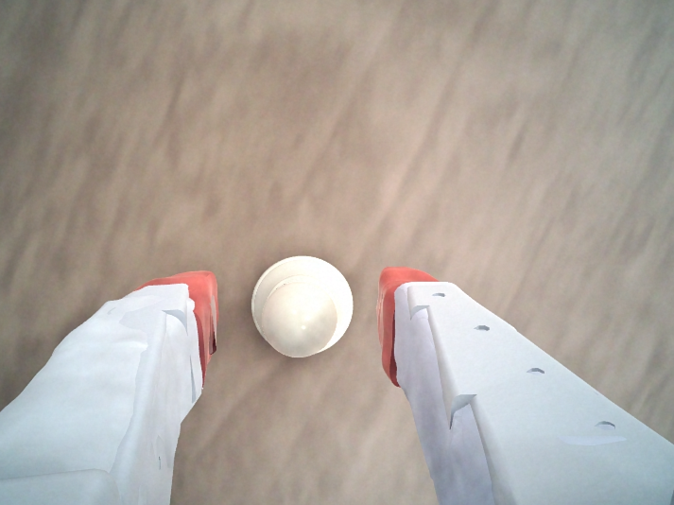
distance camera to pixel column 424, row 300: 86 mm
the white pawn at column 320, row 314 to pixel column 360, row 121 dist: 47 mm
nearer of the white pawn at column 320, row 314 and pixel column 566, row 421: Pixel column 566, row 421
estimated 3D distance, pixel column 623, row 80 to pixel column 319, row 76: 61 mm
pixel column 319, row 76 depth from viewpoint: 140 mm
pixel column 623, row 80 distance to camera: 141 mm
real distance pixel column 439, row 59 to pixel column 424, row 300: 70 mm
